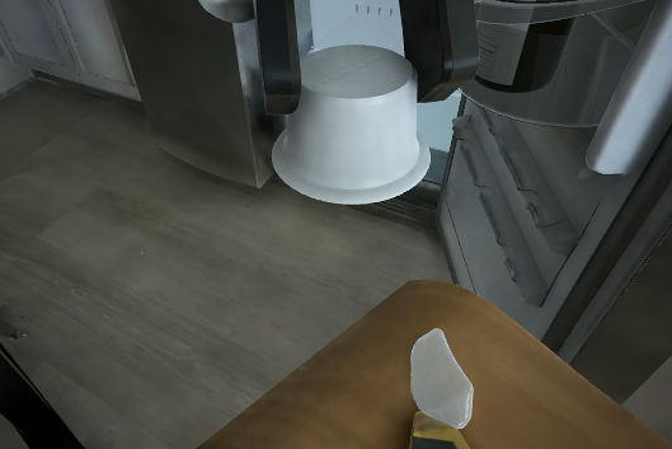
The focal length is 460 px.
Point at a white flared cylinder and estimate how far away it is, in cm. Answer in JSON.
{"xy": [344, 127], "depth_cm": 9.4}
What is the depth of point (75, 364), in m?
0.948
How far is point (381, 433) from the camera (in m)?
0.243
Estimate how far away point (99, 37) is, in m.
1.388
